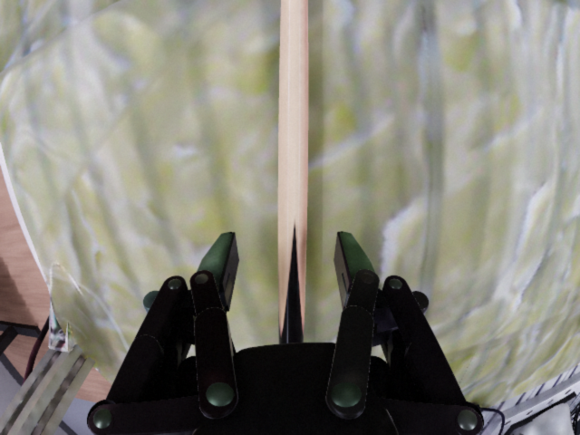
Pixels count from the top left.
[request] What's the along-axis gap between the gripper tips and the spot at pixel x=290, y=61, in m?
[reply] 0.018 metres.
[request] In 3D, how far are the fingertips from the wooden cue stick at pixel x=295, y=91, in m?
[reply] 0.076 metres.
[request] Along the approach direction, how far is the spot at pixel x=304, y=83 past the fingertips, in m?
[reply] 0.018 metres.
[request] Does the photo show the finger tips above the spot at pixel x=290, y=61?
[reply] No.
